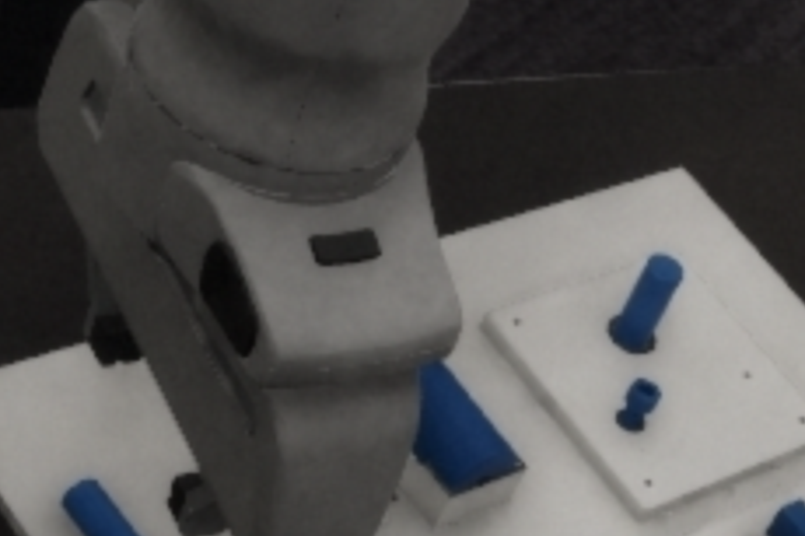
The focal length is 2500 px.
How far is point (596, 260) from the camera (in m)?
1.08
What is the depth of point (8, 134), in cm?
101.3
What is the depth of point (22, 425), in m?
0.90
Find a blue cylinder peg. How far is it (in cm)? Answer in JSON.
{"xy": [638, 331], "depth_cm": 102.9}
